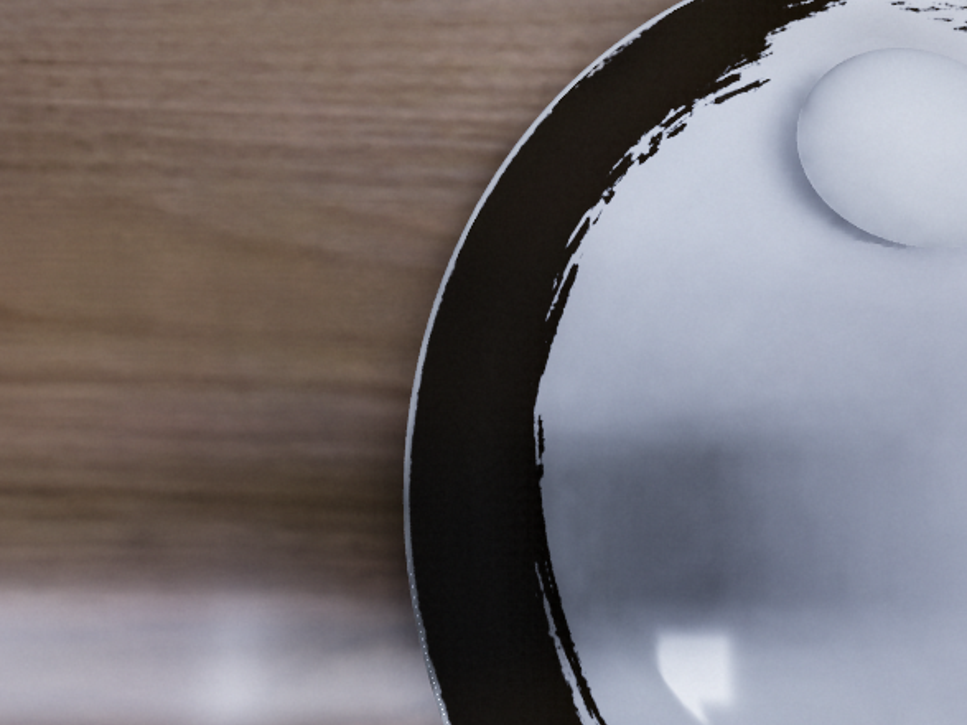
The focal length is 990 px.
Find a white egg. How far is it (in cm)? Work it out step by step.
Location: (956, 137)
Opposite edges: (884, 238), (956, 59)
Span in the image = √((956 - 884)² + (238 - 59)²) = 193 px
Actual span ≈ 4.2 cm
Distance from the camera = focal length × actual span / span in the image = 990 × 4.2 / 193 = 21.5 cm
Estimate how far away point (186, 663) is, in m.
0.211
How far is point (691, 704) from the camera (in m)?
0.217
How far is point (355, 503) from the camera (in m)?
0.221
